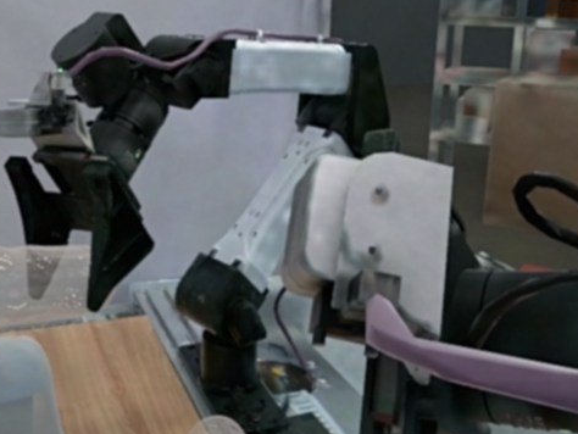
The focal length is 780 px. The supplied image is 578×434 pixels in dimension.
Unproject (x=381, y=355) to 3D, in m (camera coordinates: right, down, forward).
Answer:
(0.031, 0.047, 0.278)

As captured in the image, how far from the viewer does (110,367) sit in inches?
37.09

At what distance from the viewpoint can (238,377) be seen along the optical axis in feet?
2.870

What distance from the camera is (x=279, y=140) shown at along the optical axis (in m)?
1.223

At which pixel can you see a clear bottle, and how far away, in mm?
[55, 289], 606 mm

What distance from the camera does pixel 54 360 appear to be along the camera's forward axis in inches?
37.42

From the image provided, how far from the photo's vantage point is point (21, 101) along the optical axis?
60.0 centimetres

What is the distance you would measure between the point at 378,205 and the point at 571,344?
85 millimetres

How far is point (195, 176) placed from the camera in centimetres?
118.3

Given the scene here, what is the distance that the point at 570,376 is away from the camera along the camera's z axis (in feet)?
0.390

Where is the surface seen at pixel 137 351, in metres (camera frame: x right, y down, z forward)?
(-0.193, 0.170, 0.984)

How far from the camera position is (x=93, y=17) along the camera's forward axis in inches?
26.74

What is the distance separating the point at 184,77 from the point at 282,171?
0.716 feet

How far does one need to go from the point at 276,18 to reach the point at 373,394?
956mm
